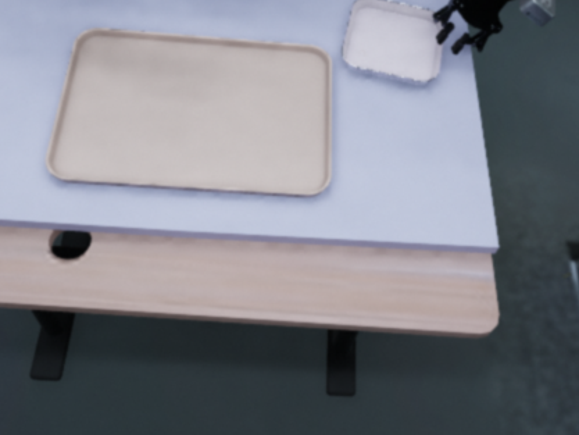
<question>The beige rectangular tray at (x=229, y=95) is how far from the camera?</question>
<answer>The camera is separated from the beige rectangular tray at (x=229, y=95) by 1027 mm.</answer>
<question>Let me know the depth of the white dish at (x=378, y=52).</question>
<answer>From the lens, the white dish at (x=378, y=52) is about 1085 mm away.</answer>
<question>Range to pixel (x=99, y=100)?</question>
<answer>The distance from the camera to pixel (x=99, y=100) comes out to 1007 mm.</answer>
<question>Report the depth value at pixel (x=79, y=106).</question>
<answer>Pixel (x=79, y=106) sits 1000 mm from the camera.</answer>
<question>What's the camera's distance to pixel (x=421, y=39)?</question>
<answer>Measured from the camera, pixel (x=421, y=39) is 1103 mm away.</answer>
